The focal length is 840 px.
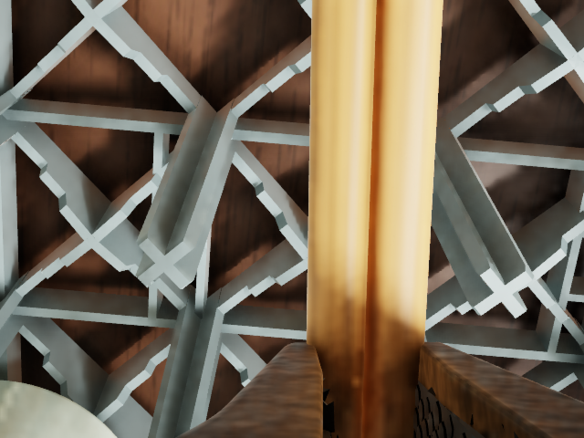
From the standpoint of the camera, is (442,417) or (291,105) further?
(291,105)

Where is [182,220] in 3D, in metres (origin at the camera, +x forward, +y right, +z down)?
(0.143, -0.019, 0.000)

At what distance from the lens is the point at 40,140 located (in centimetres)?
21.4

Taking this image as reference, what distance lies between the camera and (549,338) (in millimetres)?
227

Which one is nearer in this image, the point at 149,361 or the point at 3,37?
the point at 3,37

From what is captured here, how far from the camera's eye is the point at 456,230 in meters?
0.149

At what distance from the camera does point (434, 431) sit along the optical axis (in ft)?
0.258

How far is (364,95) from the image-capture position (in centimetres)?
7.8

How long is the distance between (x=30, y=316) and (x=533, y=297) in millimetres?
142

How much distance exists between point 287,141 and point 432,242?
0.182 feet

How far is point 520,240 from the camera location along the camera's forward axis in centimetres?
22.3

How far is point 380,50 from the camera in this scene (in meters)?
0.077

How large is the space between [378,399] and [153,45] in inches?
5.58

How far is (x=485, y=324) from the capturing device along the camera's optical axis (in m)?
0.245

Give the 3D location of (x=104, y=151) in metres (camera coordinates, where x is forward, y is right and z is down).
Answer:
(0.227, -0.051, -0.018)

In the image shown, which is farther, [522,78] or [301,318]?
[301,318]

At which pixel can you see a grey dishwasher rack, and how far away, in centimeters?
[197,162], 17.6 centimeters

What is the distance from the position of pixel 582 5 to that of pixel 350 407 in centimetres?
15.9
